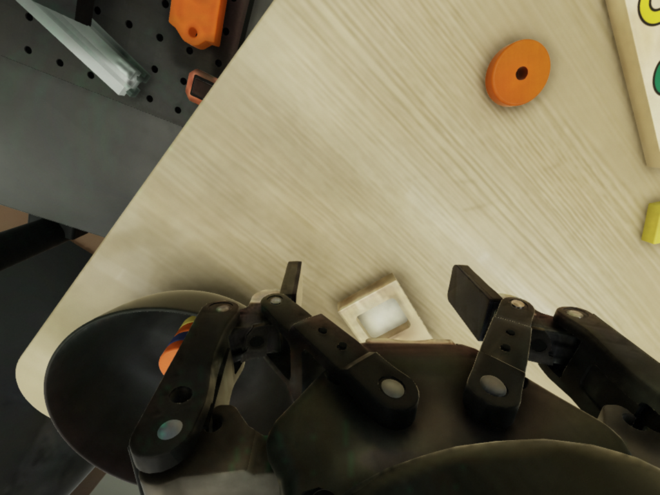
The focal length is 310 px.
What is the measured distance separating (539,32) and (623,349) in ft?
0.65

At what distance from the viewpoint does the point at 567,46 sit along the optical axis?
0.645ft

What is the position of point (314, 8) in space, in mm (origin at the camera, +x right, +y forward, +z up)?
(-9, 185, 145)

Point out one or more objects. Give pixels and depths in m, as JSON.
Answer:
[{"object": "orange disc", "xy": [514, 58], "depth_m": 0.189}]

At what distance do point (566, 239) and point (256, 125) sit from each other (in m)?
0.26

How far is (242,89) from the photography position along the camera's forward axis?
0.20m

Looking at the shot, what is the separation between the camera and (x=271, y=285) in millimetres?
252

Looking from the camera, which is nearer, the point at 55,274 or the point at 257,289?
the point at 257,289

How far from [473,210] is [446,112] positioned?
0.07m

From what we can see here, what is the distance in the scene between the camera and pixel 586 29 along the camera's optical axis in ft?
0.64

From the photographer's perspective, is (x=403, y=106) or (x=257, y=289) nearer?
(x=403, y=106)

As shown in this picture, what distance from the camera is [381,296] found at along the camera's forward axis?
0.24 m

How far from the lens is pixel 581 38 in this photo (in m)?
0.20

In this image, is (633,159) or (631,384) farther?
(633,159)

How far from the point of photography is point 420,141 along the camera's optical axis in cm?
21.5

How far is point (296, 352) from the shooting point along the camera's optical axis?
97 millimetres

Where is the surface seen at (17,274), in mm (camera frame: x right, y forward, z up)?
(-458, 448, -39)

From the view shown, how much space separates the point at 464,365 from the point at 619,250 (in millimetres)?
256
